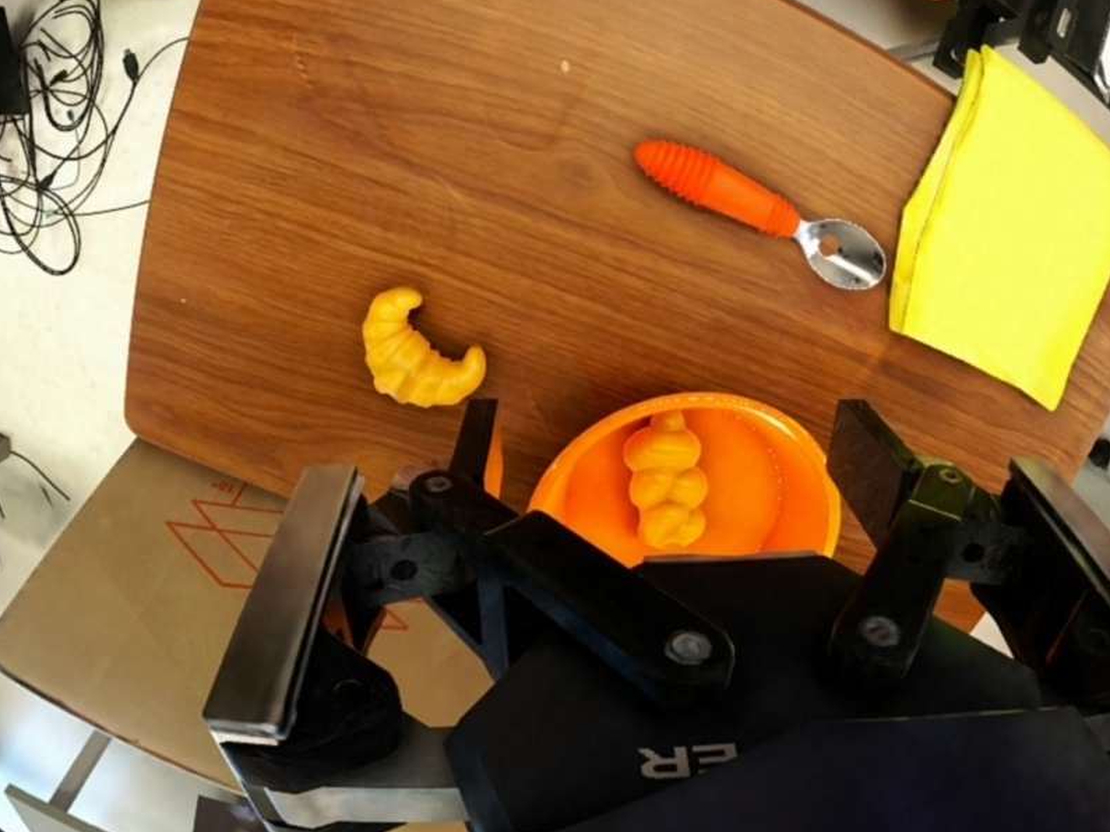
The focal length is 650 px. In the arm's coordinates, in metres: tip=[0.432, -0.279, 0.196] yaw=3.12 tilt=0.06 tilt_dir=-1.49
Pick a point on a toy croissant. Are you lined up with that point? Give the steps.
Toy croissant: at (411, 379)
Going straight down, the gripper lands at: (618, 292)
Error right in the image ≈ -0.097 m
Error up in the image ≈ -0.035 m
Image right, in the arm's axes = (cos(yaw), sin(yaw)) = (cos(3.12), sin(3.12)) = (-1.000, 0.022)
Image up, in the arm's axes = (-sin(yaw), cos(yaw)) = (-0.022, -1.000)
Move = error right × image right + error up × image up = -0.097 × (-1.000, 0.022) + (-0.035) × (-0.022, -1.000) = (0.098, 0.033) m
Goal = tip + move = (0.432, -0.279) + (0.098, 0.033) = (0.530, -0.246) m
Distance to move = √(0.098² + 0.033²) = 0.103 m
Lined up (within 0.02 m)? 0.103 ≥ 0.02, so no
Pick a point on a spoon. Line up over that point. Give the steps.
Spoon: at (862, 264)
Going straight down, the gripper lands at: (618, 292)
Error right in the image ≈ 0.124 m
Error up in the image ≈ 0.019 m
Image right, in the arm's axes = (cos(yaw), sin(yaw)) = (cos(3.12), sin(3.12)) = (-1.000, 0.022)
Image up, in the arm's axes = (-sin(yaw), cos(yaw)) = (-0.022, -1.000)
Move = error right × image right + error up × image up = 0.124 × (-1.000, 0.022) + 0.019 × (-0.022, -1.000) = (-0.124, -0.016) m
Goal = tip + move = (0.432, -0.279) + (-0.124, -0.016) = (0.308, -0.295) m
Distance to move = √((-0.124)² + (-0.016)²) = 0.125 m
Lined up to begin with (within 0.02 m)? 0.125 ≥ 0.02, so no
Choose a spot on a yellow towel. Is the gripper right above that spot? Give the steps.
Yellow towel: at (1036, 243)
Going straight down, the gripper lands at: (618, 292)
Error right in the image ≈ 0.233 m
Error up in the image ≈ 0.040 m
Image right, in the arm's axes = (cos(yaw), sin(yaw)) = (cos(3.12), sin(3.12)) = (-1.000, 0.022)
Image up, in the arm's axes = (-sin(yaw), cos(yaw)) = (-0.022, -1.000)
Move = error right × image right + error up × image up = 0.233 × (-1.000, 0.022) + 0.040 × (-0.022, -1.000) = (-0.234, -0.035) m
Goal = tip + move = (0.432, -0.279) + (-0.234, -0.035) = (0.198, -0.314) m
Distance to move = √((-0.234)² + (-0.035)²) = 0.237 m
Lined up (within 0.02 m)? 0.237 ≥ 0.02, so no
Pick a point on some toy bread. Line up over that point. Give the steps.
Toy bread: at (661, 501)
Going straight down, the gripper lands at: (618, 292)
Error right in the image ≈ 0.023 m
Error up in the image ≈ -0.101 m
Image right, in the arm's axes = (cos(yaw), sin(yaw)) = (cos(3.12), sin(3.12)) = (-1.000, 0.022)
Image up, in the arm's axes = (-sin(yaw), cos(yaw)) = (-0.022, -1.000)
Move = error right × image right + error up × image up = 0.023 × (-1.000, 0.022) + (-0.101) × (-0.022, -1.000) = (-0.021, 0.102) m
Goal = tip + move = (0.432, -0.279) + (-0.021, 0.102) = (0.411, -0.177) m
Distance to move = √((-0.021)² + 0.102²) = 0.104 m
Lined up to begin with (within 0.02 m)? 0.104 ≥ 0.02, so no
